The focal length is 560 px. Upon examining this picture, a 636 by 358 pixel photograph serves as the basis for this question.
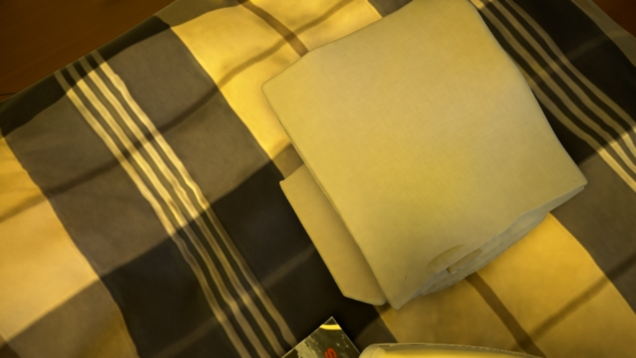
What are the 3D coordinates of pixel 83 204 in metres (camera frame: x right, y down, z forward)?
(-0.177, 0.019, 0.425)

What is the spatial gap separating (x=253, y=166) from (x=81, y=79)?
0.521 ft

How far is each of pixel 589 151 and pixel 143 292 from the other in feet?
1.170

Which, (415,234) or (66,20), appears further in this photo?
(66,20)

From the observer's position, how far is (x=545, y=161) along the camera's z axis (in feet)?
1.387

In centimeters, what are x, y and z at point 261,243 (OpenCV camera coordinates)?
(-4.3, 4.9, 42.5)

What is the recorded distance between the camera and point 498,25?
1.534 ft

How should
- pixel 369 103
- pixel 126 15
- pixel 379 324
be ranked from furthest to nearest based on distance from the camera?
pixel 126 15 → pixel 369 103 → pixel 379 324

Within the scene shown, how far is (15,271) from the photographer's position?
394 millimetres

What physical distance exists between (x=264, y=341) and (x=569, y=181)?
0.842 ft

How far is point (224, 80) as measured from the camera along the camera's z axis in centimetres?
44.7

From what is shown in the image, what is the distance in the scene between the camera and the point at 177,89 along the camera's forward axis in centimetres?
45.5

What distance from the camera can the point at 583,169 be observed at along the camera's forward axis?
429 millimetres

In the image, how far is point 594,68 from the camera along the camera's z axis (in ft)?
1.509

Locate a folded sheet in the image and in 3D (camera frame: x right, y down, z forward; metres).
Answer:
[460,124], at (0.108, -0.041, 0.424)

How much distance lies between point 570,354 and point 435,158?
16.5cm

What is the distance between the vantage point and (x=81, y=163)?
0.441m

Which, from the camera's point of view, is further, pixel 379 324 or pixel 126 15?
pixel 126 15
